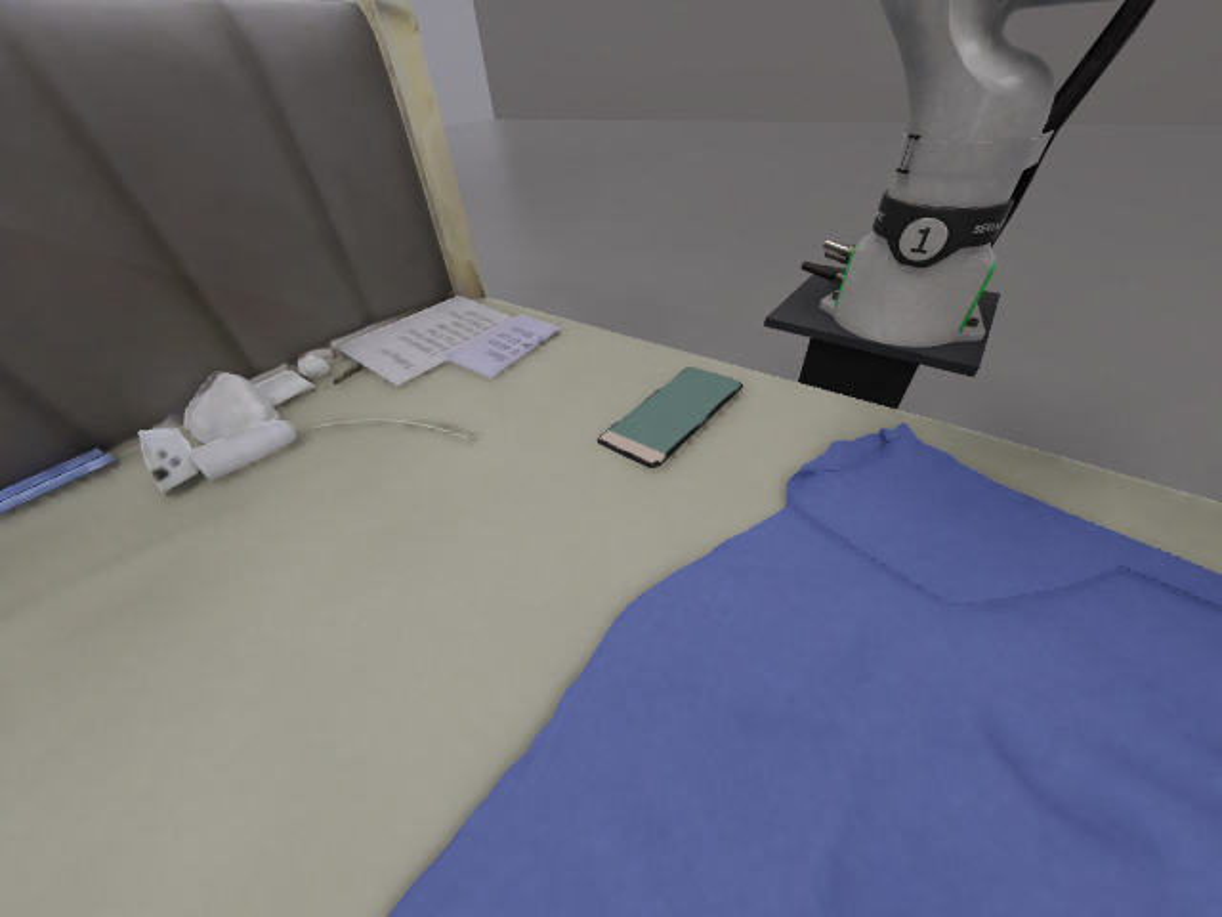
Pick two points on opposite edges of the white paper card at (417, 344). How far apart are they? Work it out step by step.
Actual size: about 20.4 cm
Edge pixels: (365, 366), (496, 311)
Apparent size = sqrt((496 - 365)^2 + (366 - 311)^2) = 142 px
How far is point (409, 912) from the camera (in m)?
0.188
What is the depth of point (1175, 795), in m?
0.206
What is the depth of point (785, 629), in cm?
27.8
